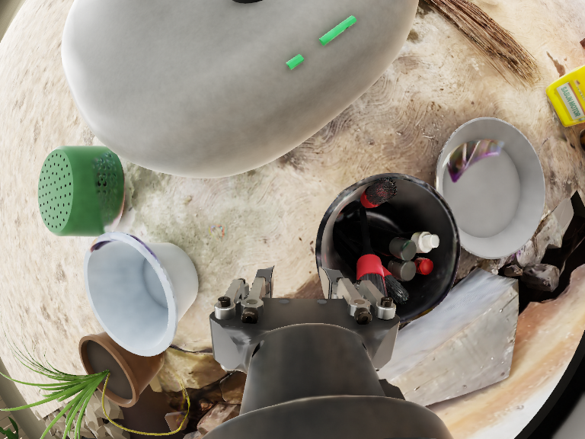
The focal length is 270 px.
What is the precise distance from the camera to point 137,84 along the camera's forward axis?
0.691 ft

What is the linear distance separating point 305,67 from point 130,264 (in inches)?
19.93

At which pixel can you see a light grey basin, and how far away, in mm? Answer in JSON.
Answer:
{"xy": [479, 161], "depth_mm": 392}

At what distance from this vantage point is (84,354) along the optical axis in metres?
0.435

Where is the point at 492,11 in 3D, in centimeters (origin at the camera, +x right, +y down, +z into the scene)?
(45.5, -47.5, 34.9)

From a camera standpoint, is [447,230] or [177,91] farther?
[447,230]

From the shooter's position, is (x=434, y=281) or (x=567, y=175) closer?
(x=434, y=281)

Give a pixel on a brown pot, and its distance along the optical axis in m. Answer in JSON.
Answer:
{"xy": [119, 388], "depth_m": 0.429}

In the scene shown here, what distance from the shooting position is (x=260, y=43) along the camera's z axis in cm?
19.3

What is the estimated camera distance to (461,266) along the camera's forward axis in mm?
416

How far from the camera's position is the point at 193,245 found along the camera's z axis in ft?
1.649

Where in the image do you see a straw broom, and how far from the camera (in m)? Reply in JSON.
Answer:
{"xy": [485, 26], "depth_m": 0.336}

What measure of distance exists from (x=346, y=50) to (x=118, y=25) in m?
0.267

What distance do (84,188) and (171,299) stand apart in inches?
10.52

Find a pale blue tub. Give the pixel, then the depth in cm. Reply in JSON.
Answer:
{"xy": [122, 266], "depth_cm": 46.7}

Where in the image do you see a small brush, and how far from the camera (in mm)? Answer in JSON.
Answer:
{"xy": [374, 199], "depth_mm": 269}

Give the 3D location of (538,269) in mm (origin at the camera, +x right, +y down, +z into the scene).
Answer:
(476, 96, 352)

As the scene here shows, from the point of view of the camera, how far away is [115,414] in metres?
0.664

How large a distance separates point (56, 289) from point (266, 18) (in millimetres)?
966

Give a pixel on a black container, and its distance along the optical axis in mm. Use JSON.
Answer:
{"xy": [379, 245], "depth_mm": 338}

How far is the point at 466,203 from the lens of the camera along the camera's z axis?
40.3 cm

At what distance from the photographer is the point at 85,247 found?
56.8 centimetres

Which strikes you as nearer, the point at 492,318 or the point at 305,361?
the point at 305,361
